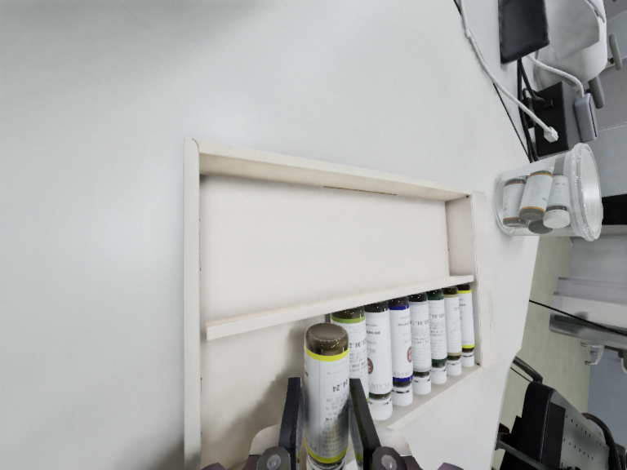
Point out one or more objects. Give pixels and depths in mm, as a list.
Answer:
- white bottle (331, 430): 101 mm
- container (521, 193): 267 mm

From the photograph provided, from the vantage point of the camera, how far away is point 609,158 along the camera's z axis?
1.002 meters

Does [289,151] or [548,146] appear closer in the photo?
[289,151]

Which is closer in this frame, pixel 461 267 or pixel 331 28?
pixel 331 28

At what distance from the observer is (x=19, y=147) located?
0.277 feet

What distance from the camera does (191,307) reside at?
8.7cm

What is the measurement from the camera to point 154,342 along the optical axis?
0.337 ft

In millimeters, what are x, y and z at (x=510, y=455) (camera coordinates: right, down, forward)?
(319, 357, 335)

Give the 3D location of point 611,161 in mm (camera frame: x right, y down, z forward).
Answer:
(1430, -351, 994)

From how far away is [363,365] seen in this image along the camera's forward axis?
0.133m

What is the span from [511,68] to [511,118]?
96 mm

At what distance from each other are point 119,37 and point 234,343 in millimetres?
168

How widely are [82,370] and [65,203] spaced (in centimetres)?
7.3

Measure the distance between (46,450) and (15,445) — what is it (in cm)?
1.0

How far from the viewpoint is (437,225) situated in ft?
0.733

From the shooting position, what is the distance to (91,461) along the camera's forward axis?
0.090 metres

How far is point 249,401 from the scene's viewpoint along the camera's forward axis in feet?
0.397

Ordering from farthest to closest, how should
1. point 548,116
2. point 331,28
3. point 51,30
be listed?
point 548,116
point 331,28
point 51,30
